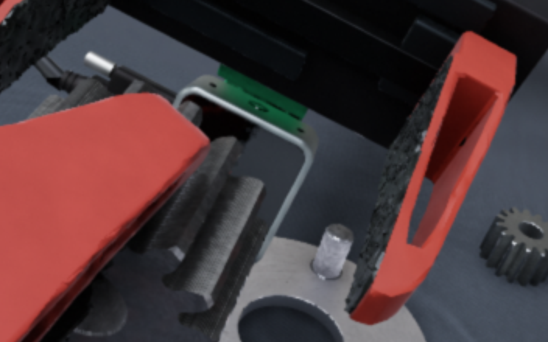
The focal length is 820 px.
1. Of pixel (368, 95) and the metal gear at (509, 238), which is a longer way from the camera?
The metal gear at (509, 238) sits farther back.
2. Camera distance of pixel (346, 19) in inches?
7.4 inches, roughly.
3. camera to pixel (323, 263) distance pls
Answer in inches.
16.0 inches.
